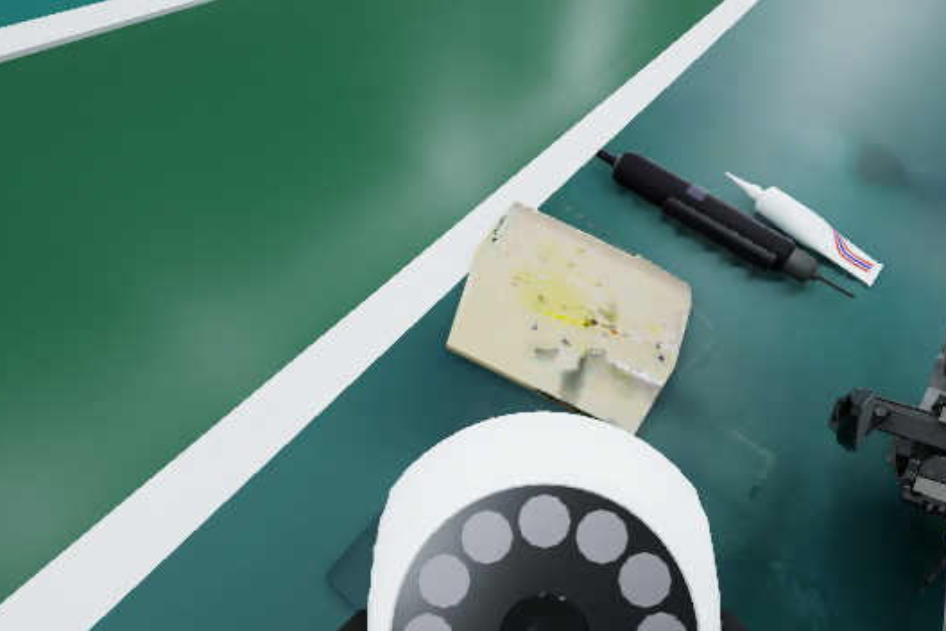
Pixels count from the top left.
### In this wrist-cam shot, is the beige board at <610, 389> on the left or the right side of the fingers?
Easy: right.

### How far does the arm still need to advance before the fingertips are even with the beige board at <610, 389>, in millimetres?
Around 281mm forward.

